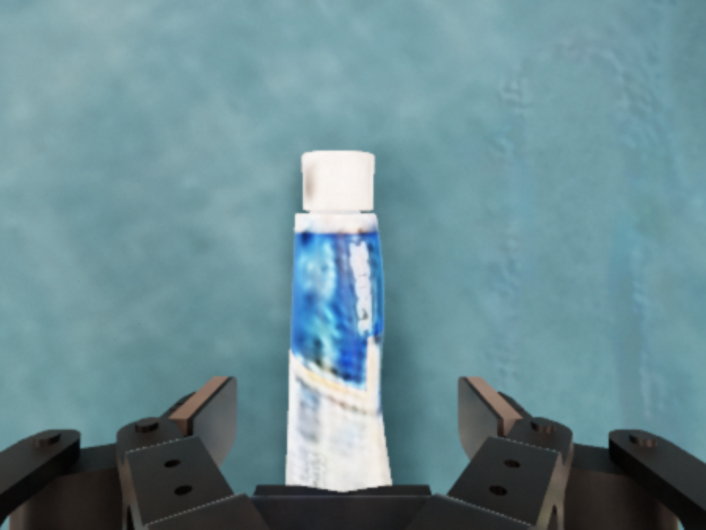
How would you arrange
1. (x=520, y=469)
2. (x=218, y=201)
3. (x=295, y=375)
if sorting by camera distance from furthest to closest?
(x=218, y=201) → (x=295, y=375) → (x=520, y=469)

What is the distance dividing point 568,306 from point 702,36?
0.458ft

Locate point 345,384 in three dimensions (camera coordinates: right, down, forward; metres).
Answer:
(-0.003, 0.044, 0.159)

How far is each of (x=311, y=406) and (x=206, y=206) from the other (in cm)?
9.9

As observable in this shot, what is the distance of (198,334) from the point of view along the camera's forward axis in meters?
0.191

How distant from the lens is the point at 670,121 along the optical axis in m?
0.184

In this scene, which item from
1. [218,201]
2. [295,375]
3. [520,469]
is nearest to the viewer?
[520,469]

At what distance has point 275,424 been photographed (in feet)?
0.635

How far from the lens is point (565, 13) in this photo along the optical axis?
0.593 feet

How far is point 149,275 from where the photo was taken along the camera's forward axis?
19.0 centimetres

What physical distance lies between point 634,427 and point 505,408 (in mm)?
124

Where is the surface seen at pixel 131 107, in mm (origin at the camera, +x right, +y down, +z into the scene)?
(-103, -74, 185)

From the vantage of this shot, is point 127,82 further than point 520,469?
Yes

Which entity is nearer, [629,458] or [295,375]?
[629,458]

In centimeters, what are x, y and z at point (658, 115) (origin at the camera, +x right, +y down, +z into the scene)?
(14.0, -7.0, 18.3)

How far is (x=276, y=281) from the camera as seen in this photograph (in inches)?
7.45

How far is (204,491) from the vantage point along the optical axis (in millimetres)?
64

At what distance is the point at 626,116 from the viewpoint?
0.183 metres

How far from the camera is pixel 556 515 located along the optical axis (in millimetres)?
73

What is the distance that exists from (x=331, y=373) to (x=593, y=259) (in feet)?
0.423

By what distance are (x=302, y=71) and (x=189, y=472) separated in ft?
0.552

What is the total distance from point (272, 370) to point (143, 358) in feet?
0.193

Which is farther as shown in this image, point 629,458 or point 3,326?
point 3,326
